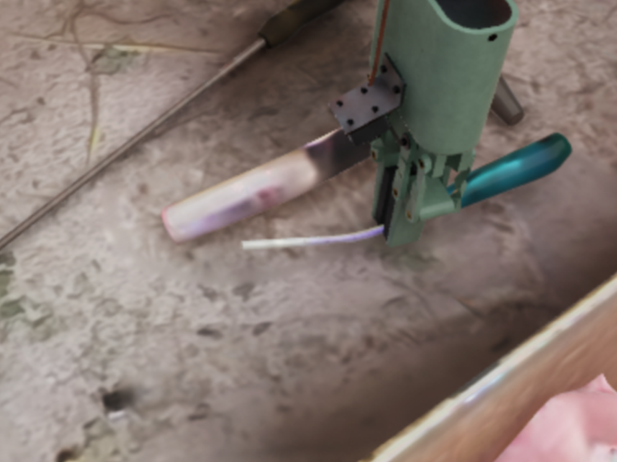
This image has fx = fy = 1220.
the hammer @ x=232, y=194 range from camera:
818 mm.
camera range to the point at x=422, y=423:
512 mm.
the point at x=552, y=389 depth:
582 mm.
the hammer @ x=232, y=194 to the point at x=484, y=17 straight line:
253 mm.
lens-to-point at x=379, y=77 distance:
709 mm.
